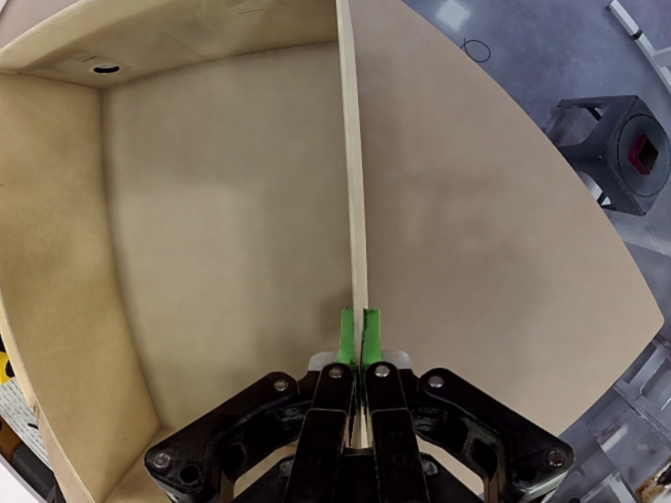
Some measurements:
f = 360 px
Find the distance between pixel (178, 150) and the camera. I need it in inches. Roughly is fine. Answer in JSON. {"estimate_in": 9}
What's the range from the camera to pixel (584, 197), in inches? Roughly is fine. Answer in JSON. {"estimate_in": 10}
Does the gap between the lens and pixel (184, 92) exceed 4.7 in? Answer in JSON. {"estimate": true}
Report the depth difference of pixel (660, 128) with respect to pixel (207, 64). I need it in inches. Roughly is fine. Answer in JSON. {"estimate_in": 15}
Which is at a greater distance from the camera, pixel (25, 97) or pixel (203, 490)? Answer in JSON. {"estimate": "pixel (25, 97)"}
